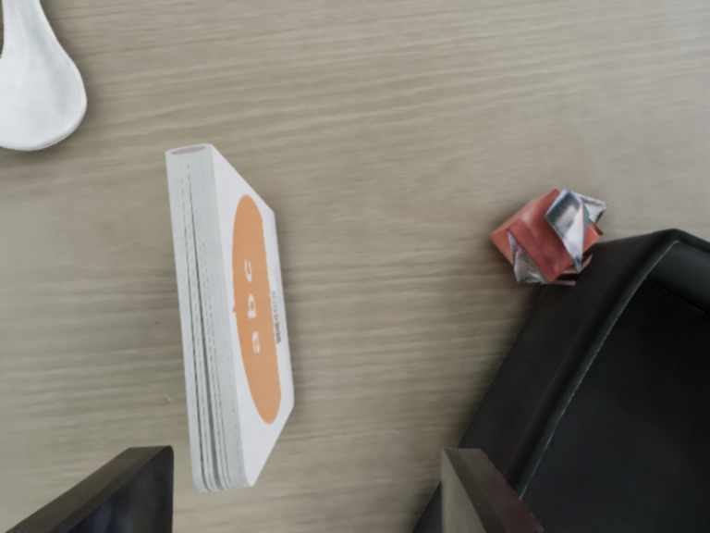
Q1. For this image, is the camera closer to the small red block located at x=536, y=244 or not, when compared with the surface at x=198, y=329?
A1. No.

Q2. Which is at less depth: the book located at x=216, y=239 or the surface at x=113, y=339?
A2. The book located at x=216, y=239.

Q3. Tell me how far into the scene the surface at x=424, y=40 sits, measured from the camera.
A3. 22.6cm.

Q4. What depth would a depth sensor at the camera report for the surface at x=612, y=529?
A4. 20.3cm.

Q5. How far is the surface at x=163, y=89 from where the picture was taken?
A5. 22.3cm.

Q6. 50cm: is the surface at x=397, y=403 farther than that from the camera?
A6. No.

